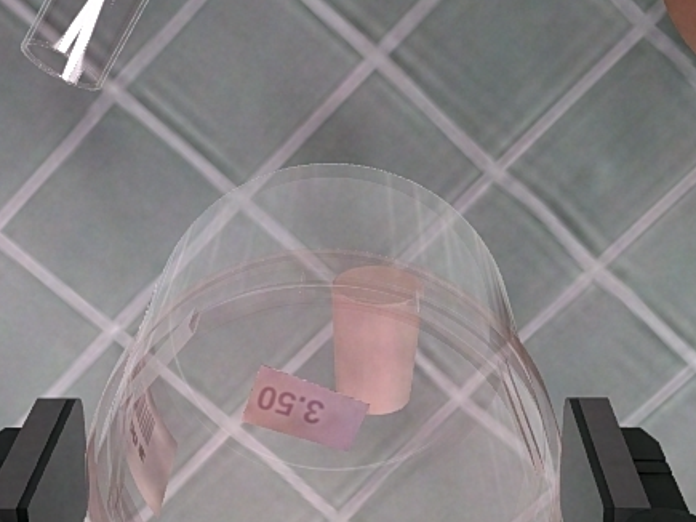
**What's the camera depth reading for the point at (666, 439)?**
323 mm.

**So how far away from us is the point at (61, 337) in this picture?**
314 mm.

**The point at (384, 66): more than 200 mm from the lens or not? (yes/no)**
Yes.

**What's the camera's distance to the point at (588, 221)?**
302 mm.

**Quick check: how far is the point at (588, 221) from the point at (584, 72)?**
37 mm.

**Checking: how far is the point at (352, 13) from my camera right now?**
285 mm.

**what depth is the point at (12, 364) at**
316 mm.

